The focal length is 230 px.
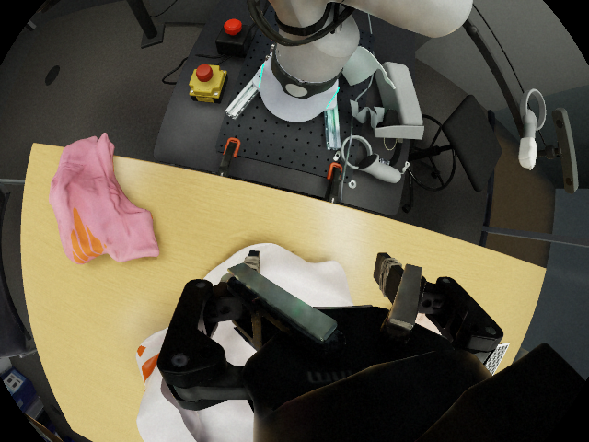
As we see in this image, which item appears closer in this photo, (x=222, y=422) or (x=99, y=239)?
(x=222, y=422)

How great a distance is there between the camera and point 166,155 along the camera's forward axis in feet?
1.44

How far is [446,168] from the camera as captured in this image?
1579mm

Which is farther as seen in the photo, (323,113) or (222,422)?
(323,113)

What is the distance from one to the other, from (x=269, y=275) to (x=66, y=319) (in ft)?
1.52

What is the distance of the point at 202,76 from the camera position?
359mm

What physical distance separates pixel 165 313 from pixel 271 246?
0.722ft

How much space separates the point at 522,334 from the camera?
0.58 metres

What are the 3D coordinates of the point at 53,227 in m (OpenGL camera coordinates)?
(-0.464, -0.013, -0.266)

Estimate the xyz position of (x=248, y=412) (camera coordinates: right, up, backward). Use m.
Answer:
(-0.068, -0.284, -0.254)

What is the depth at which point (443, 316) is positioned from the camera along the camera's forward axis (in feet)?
0.37

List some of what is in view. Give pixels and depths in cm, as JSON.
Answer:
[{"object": "controller", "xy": [392, 173], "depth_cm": 48.0}, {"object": "pink cloth", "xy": [77, 182], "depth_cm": 23.3}, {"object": "stop button", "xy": [238, 33], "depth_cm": 38.0}, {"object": "emergency stop", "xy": [201, 83], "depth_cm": 38.5}]

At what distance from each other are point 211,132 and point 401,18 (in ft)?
1.38

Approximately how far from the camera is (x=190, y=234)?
32.3 cm

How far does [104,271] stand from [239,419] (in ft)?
1.07

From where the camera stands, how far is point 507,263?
482 millimetres

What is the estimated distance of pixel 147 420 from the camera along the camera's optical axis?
17.8 centimetres

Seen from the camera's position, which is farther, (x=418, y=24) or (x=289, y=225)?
(x=289, y=225)
